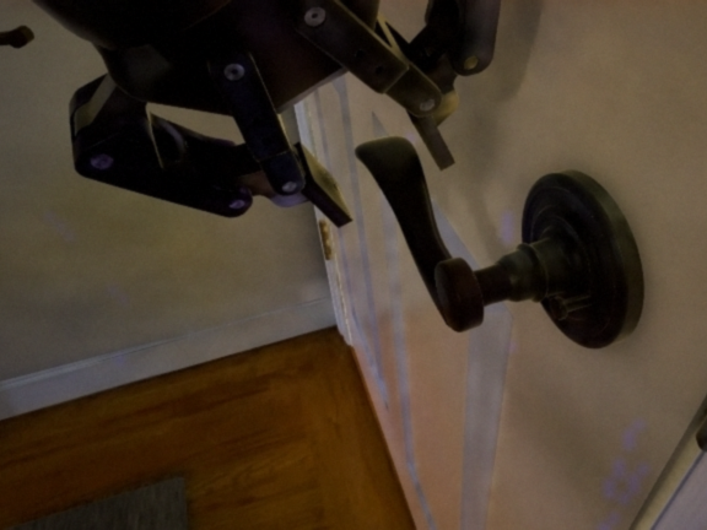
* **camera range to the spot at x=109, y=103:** 15.0 cm
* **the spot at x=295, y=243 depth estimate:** 120.0 cm
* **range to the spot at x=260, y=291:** 126.3 cm
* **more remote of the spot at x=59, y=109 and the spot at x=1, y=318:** The spot at x=1, y=318
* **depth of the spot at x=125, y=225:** 106.2 cm
